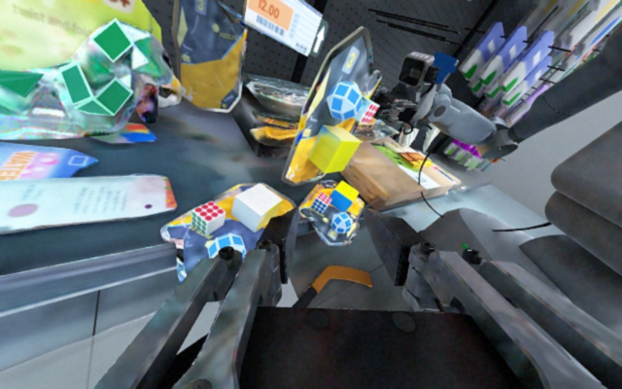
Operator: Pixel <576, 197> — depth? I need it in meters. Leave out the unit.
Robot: 0.305
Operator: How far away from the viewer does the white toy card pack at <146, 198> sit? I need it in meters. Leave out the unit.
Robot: 0.242
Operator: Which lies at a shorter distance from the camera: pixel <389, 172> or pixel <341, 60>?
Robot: pixel <341, 60>
